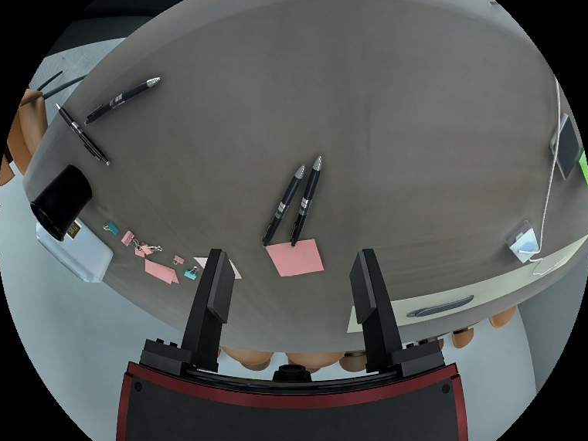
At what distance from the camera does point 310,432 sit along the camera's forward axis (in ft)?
0.145

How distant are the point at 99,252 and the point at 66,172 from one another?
232 mm

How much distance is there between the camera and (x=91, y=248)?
0.307 m

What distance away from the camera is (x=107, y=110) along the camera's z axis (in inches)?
5.39

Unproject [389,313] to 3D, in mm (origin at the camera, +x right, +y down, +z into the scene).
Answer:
(46, 45, 86)

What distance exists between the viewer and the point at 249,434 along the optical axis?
43 mm

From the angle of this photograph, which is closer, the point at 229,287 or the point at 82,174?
the point at 229,287

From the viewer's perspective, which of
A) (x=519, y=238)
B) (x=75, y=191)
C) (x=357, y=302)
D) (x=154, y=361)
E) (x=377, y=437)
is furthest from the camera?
(x=519, y=238)

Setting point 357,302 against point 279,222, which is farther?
point 279,222

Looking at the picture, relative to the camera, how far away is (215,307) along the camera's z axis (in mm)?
94

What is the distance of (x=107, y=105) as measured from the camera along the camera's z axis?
0.131 meters

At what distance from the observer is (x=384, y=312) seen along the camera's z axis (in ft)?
0.283

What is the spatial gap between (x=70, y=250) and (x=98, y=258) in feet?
0.254

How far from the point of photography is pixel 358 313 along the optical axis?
107 millimetres

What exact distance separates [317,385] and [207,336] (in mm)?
57

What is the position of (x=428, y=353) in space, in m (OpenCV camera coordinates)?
(0.060, 0.059, 0.064)

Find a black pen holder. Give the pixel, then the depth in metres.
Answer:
(62,203), 0.165 metres

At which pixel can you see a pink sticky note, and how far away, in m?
[287, 256], 0.311 m

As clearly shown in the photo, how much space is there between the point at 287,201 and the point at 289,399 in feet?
0.624
